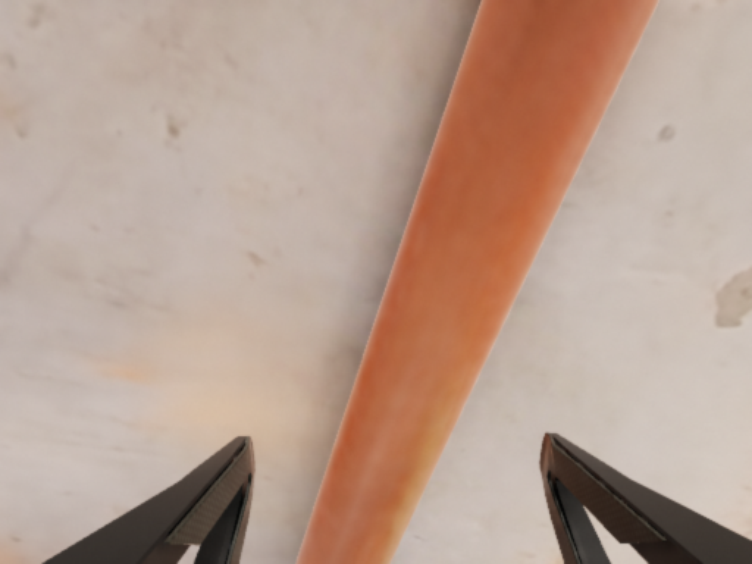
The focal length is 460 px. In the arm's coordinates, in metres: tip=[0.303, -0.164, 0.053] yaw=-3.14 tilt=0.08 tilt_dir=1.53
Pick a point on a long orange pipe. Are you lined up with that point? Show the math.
Long orange pipe: at (525, 74)
Spot straight below the gripper: (393, 351)
Offset right in the image ≈ 0.040 m
Offset up in the image ≈ 0.111 m
Image right, in the arm's axes = (cos(yaw), sin(yaw)) = (cos(-3.14), sin(-3.14)) = (-1.000, -0.002)
Image up, in the arm's axes = (-sin(yaw), cos(yaw)) = (0.002, -1.000)
Move = offset right * image right + offset up * image up = 0.040 * (-1.000, -0.002) + 0.111 * (0.002, -1.000) = (-0.040, -0.111) m
Goal = tip + move = (0.303, -0.164) + (-0.040, -0.111) = (0.263, -0.275) m
Length of the move = sqrt((-0.040)^2 + (-0.111)^2) = 0.118 m
Lined up (within 0.02 m)? 0.118 >= 0.02, so no
